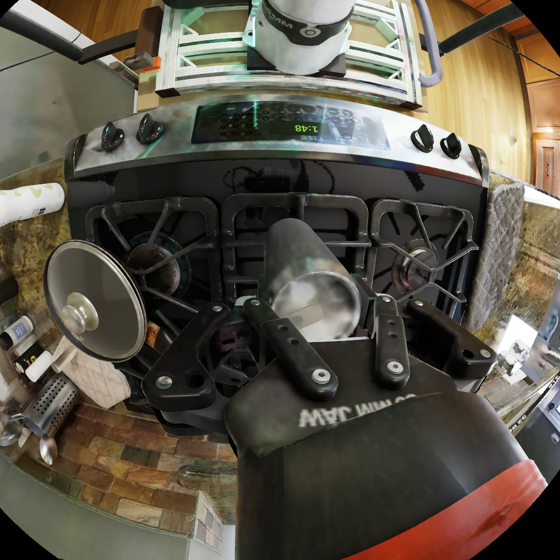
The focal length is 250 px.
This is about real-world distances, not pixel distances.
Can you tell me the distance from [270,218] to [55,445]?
2.363ft

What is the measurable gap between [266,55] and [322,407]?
0.45 m

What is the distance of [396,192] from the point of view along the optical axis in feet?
1.15

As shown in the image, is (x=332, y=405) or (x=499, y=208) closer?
(x=332, y=405)

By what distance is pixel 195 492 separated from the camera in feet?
1.20

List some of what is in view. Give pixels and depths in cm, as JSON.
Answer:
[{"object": "glass lid", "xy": [96, 295], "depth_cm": 25.8}, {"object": "grate", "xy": [228, 278], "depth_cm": 32.8}, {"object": "gray quilted oven mitt", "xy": [505, 237], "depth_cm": 37.0}, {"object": "steel utensil holder", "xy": [53, 394], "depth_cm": 39.2}, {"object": "pan", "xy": [164, 341], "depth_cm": 30.6}]

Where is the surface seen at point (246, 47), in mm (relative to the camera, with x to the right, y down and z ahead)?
(-51, -401, 292)

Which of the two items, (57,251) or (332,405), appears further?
(57,251)

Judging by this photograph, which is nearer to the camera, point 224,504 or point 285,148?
point 285,148

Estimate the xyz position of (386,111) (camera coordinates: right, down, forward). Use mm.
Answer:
(197, -297, 345)

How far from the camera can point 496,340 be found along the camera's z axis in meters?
0.52

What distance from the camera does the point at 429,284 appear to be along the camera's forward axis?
35.4 cm

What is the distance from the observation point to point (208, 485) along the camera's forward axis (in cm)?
36.3

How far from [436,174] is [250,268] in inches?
14.01

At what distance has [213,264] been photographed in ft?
1.13

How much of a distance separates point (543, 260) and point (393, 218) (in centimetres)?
61.0

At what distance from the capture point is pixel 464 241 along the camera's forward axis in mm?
365

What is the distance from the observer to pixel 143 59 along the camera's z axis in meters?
0.24
